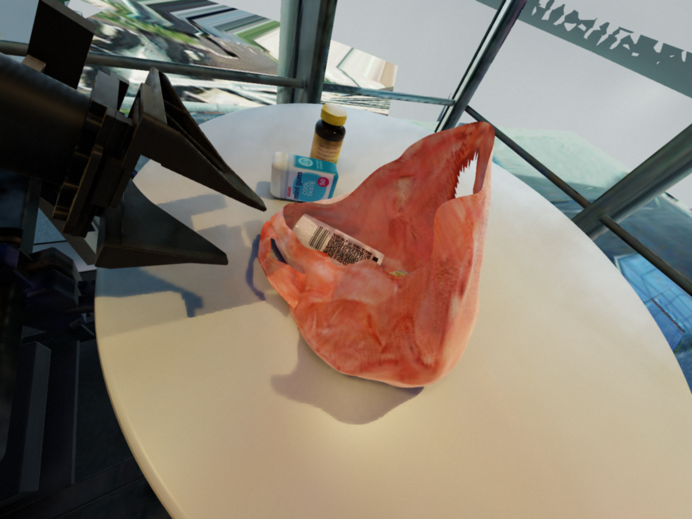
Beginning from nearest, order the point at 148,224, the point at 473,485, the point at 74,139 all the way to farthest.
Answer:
1. the point at 74,139
2. the point at 148,224
3. the point at 473,485

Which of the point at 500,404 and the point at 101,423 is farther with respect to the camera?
the point at 101,423

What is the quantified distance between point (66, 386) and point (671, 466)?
4.917 ft

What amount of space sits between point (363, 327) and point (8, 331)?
13.12 inches

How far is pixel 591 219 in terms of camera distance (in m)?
1.05

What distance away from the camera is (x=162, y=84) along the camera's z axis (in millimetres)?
190

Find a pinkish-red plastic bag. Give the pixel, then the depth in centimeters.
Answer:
(352, 307), 22.0 centimeters

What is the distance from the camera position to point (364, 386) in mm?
267

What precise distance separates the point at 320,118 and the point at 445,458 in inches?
25.73

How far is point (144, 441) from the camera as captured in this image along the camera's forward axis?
19.8 cm

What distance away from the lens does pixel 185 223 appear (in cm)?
33.0

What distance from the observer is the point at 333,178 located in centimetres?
38.5

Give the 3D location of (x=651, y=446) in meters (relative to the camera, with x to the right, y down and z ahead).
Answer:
(0.368, 0.225, 0.317)

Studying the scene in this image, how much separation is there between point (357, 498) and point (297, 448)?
6.1 cm

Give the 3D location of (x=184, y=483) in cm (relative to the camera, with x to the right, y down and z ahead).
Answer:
(-11.7, 16.2, 19.1)

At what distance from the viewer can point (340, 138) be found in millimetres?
419

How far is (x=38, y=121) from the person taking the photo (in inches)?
5.18

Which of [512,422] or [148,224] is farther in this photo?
[512,422]
